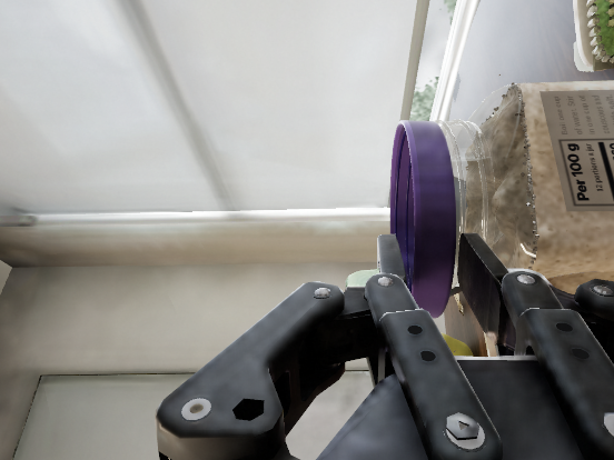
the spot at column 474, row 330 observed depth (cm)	64.0
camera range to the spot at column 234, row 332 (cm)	204.4
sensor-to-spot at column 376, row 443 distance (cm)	7.4
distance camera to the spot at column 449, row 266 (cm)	15.8
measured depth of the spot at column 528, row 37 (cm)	41.9
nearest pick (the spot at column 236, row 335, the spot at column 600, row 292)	spot at column 600, row 292
